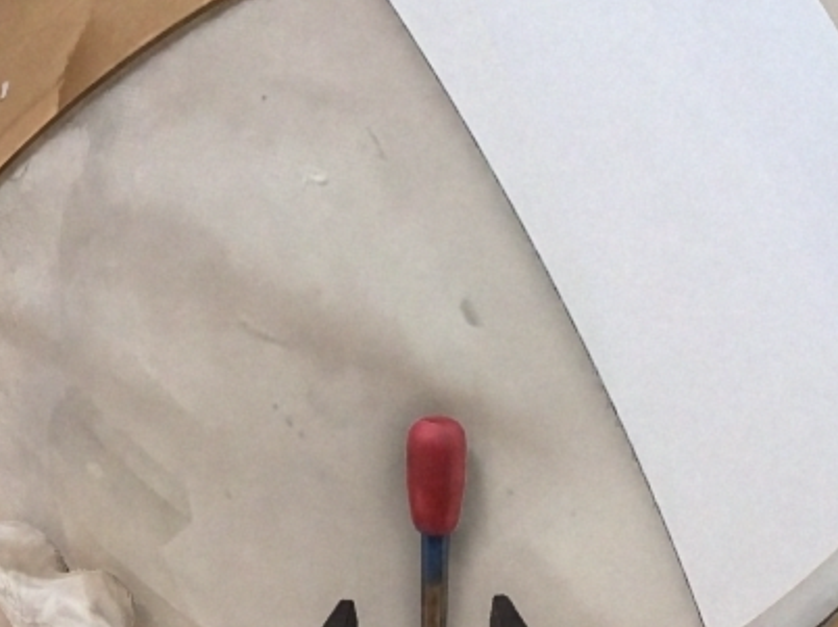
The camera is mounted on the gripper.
sideways move needed to align with the short pencil at [432, 573] in inches?
0.1in right.
How far must the end effector move forward until its tips are level with the large white sheet at [722, 105]?
A: 1.4in
B: 3.7in
C: 0.9in
D: 2.3in
D
What's the approach distance from the fingertips to the short pencil at [432, 573] in inches?
0.5in.
